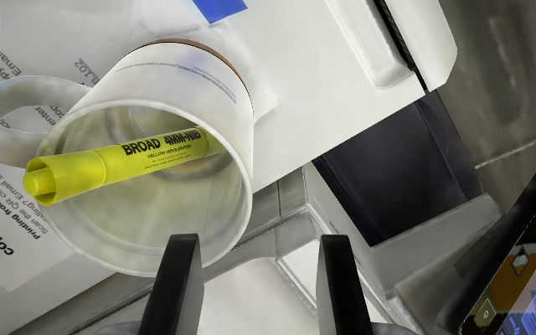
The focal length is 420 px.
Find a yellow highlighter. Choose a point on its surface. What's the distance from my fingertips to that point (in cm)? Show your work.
Where the fingertips would meet: pixel (258, 259), depth: about 11.3 cm
Yellow highlighter: pixel (141, 162), depth: about 18.9 cm
Forward = object depth - fingertip depth = 18.9 - 11.3 = 7.6 cm
Right of the fingertips: about -5.5 cm
Down from the fingertips: about -2.7 cm
Total distance = sqrt(forward^2 + right^2 + down^2) = sqrt(7.6^2 + (-5.5)^2 + (-2.7)^2) = 9.8 cm
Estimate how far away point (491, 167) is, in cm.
147.2
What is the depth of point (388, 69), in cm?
28.1
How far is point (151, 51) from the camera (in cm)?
20.7
